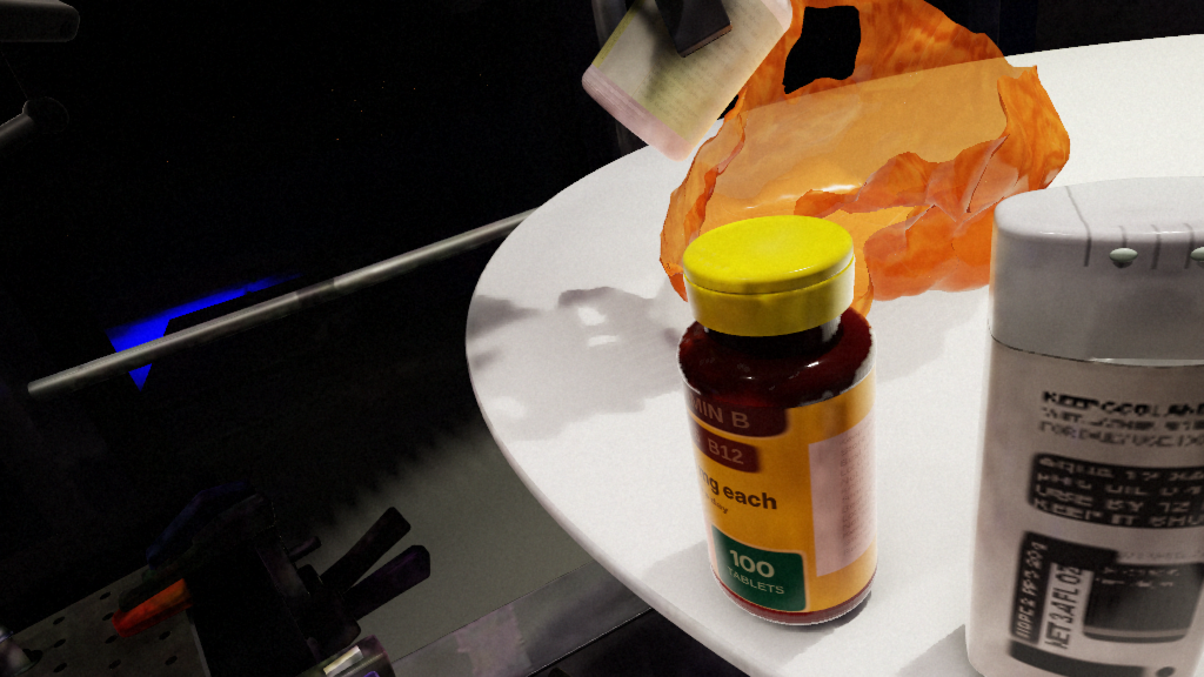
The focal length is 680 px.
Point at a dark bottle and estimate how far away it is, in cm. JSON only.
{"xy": [744, 394], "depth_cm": 15.8}
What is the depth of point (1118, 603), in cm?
14.1
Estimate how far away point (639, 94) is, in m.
0.264
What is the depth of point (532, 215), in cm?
60.8
